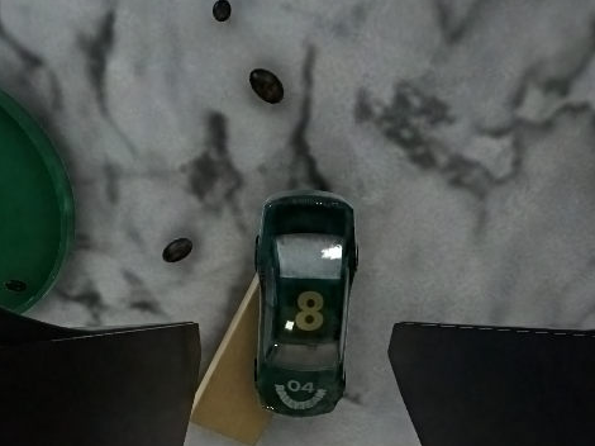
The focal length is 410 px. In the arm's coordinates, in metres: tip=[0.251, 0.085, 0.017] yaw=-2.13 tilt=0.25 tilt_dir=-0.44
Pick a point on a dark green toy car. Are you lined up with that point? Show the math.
Dark green toy car: at (308, 232)
Going straight down, the gripper lands at: (293, 311)
Gap right in the picture ~ 0.003 m
Gap up in the picture ~ 0.028 m
Picture right, in the arm's axes = (cos(yaw), sin(yaw)) = (cos(-2.13), sin(-2.13)) = (-0.531, -0.848)
Picture up, in the arm's axes = (-sin(yaw), cos(yaw)) = (0.848, -0.531)
Move = gap right * picture right + gap up * picture up = 0.003 * (-0.531, -0.848) + 0.028 * (0.848, -0.531) = (0.022, -0.017) m
Target = tip + move = (0.251, 0.085) + (0.022, -0.017) = (0.273, 0.068) m
Distance to move = sqrt(0.022**2 + (-0.017)**2) = 0.028 m
Lined up (within 0.02 m)? 0.028 >= 0.02, so no
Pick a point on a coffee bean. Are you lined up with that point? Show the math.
Coffee bean: at (266, 91)
Going straight down, the gripper lands at: (293, 311)
Gap right in the picture ~ -0.009 m
Gap up in the picture ~ 0.062 m
Picture right, in the arm's axes = (cos(yaw), sin(yaw)) = (cos(-2.13), sin(-2.13)) = (-0.531, -0.848)
Picture up, in the arm's axes = (-sin(yaw), cos(yaw)) = (0.848, -0.531)
Move = gap right * picture right + gap up * picture up = -0.009 * (-0.531, -0.848) + 0.062 * (0.848, -0.531) = (0.057, -0.025) m
Target = tip + move = (0.251, 0.085) + (0.057, -0.025) = (0.308, 0.060) m
Distance to move = sqrt(0.057**2 + (-0.025)**2) = 0.062 m
Lined up (within 0.02 m)? 0.062 >= 0.02, so no
